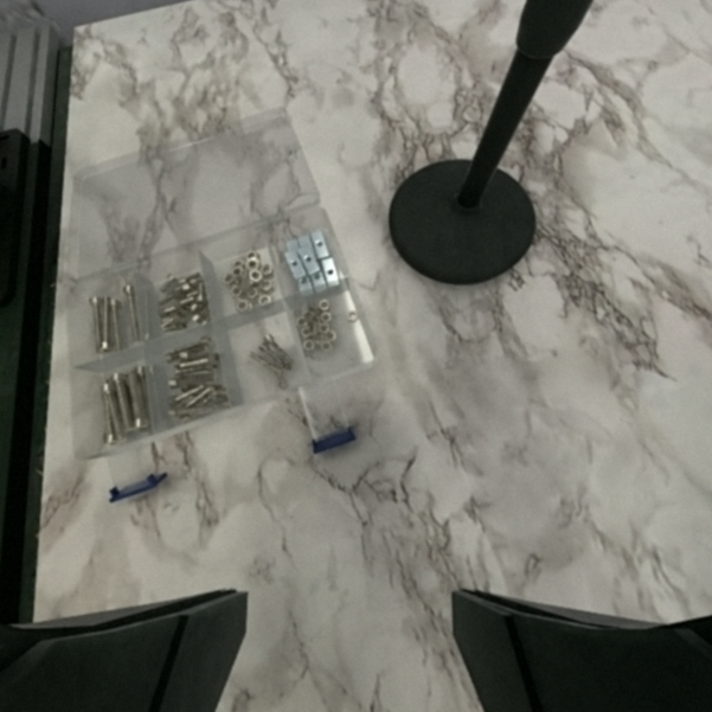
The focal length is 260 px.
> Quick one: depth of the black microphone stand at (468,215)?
It's 0.188 m away.
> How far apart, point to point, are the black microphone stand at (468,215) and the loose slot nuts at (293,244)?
It comes to 0.131 m.
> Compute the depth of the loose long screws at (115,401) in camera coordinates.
Roughly 0.175 m from the viewpoint.
